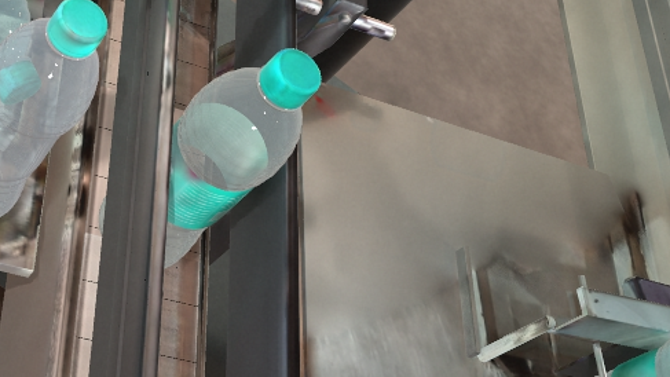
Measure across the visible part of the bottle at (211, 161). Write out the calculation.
True size ~ 6.0 cm
Opposite edges: (176, 122), (243, 197)
Size in the image = sqrt((243 - 176)**2 + (197 - 122)**2) = 101 px
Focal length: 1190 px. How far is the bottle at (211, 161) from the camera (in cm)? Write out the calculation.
Depth = focal length * true size / size in the image = 1190 * 6.0 / 101 = 70.7 cm
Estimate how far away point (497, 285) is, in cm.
112.2
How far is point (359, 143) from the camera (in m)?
1.138
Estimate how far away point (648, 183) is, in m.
1.298
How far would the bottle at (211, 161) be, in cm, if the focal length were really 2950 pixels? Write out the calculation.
Depth = focal length * true size / size in the image = 2950 * 6.0 / 101 = 175.2 cm
